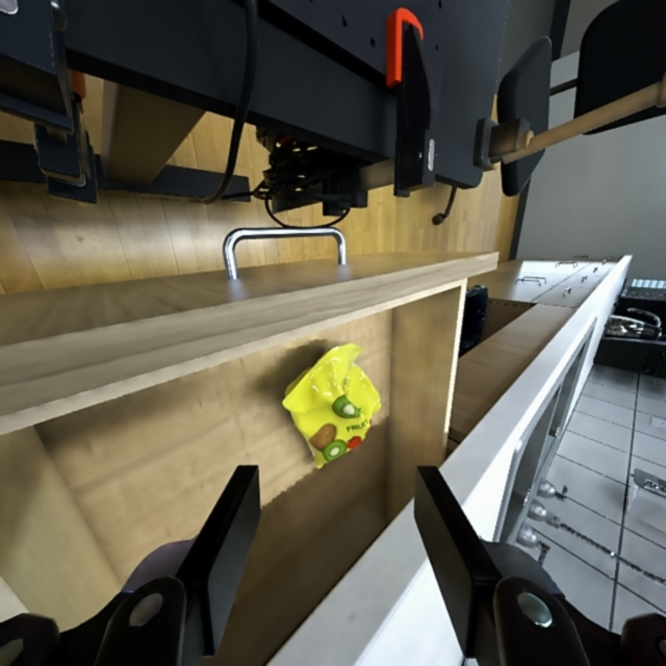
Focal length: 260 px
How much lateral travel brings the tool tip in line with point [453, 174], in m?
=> 0.132 m to the right
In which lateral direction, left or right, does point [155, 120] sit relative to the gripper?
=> left
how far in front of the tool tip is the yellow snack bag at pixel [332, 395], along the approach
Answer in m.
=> 0.135 m
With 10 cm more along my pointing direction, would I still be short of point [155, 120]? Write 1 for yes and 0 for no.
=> 1
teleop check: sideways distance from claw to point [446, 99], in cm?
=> 10.9 cm to the right
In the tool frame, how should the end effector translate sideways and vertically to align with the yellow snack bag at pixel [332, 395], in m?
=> 0.002 m to the left, 0.022 m down
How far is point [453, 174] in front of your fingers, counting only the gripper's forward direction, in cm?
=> 22.3 cm
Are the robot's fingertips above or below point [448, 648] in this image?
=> above
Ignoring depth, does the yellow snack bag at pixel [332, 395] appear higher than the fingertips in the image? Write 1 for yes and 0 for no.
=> 1
